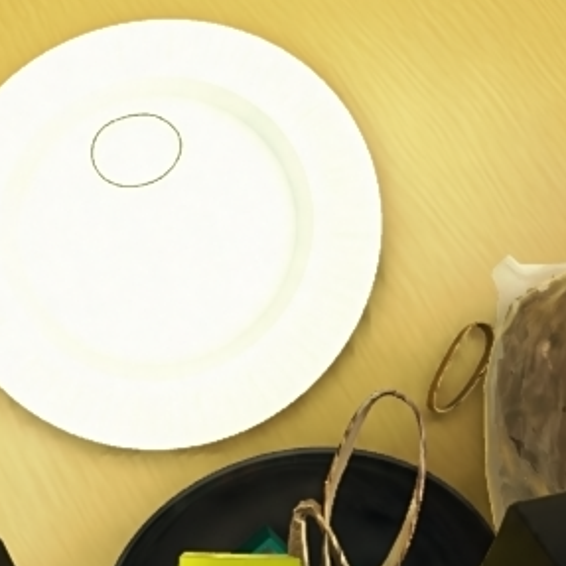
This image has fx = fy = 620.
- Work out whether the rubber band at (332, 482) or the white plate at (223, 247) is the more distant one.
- The white plate.
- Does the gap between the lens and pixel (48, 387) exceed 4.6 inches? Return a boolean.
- True
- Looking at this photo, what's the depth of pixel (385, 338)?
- About 12.3 inches.
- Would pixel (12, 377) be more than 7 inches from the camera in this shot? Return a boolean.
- True
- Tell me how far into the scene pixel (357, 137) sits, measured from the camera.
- About 12.0 inches.
